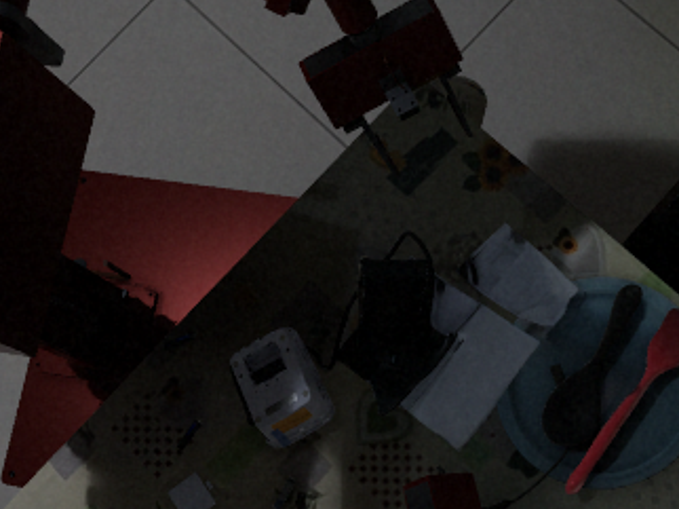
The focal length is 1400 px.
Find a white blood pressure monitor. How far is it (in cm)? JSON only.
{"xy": [292, 419], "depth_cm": 174.8}
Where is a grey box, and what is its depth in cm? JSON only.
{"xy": [488, 349], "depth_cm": 165.5}
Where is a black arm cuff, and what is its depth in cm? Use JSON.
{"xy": [380, 347], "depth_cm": 171.1}
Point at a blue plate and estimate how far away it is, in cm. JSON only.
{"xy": [521, 406], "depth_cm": 174.6}
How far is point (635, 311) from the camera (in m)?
1.751
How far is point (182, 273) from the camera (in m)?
2.414
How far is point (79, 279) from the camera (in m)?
2.235
